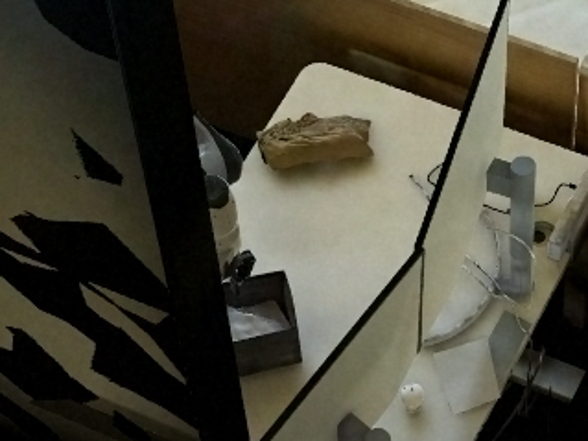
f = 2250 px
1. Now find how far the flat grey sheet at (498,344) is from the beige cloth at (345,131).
1.9 feet or so.
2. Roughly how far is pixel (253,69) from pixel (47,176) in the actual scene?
Just about 8.8 feet.
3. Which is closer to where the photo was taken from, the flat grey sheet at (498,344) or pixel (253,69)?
The flat grey sheet at (498,344) is nearer.
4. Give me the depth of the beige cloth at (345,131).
It's about 15.6 feet away.
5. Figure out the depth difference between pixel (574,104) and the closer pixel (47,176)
7.2 feet.
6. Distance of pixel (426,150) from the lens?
Estimated at 15.8 feet.
